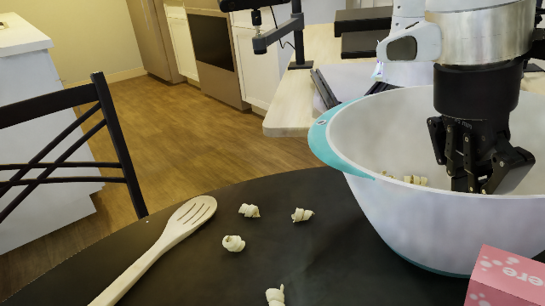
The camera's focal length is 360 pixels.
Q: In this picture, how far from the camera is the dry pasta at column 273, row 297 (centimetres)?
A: 39.8 cm
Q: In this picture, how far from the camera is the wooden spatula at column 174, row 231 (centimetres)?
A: 52.5 cm
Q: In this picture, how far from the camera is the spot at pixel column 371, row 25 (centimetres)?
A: 146.3 cm
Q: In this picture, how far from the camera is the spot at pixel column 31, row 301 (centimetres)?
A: 45.0 cm
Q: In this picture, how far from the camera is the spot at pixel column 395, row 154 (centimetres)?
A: 54.0 cm
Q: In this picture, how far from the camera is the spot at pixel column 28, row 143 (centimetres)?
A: 162.1 cm
